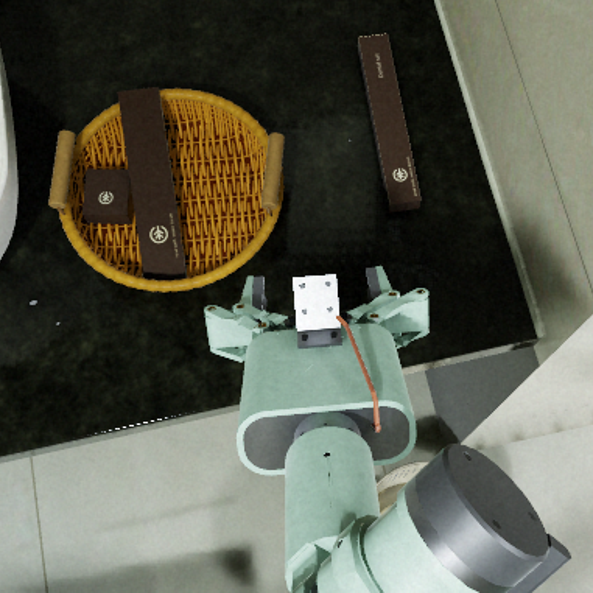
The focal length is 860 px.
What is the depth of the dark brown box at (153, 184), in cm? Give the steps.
Actual size ≈ 3.9 cm
Edge pixels: (130, 188), (172, 182)
Apparent size = √((172 − 130)² + (188 − 182)²) = 42 px
Distance = focal length × actual size ÷ apparent size = 860 × 3.9 ÷ 42 = 79.9 cm
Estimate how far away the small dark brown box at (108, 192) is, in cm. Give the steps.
Actual size ≈ 5.2 cm
Edge pixels: (108, 169), (108, 224)
Apparent size = 224 − 169 = 55 px
Distance = focal length × actual size ÷ apparent size = 860 × 5.2 ÷ 55 = 81.3 cm
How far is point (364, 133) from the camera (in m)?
0.883
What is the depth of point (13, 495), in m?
1.496
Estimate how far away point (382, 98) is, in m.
0.873
